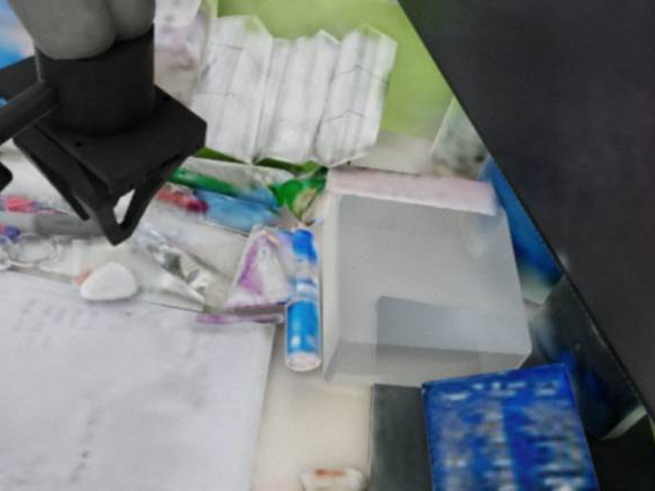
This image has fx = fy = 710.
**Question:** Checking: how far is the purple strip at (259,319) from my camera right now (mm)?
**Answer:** 491 millimeters

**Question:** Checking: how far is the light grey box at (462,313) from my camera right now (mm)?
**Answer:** 467 millimeters

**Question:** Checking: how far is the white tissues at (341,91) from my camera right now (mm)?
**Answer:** 532 millimeters

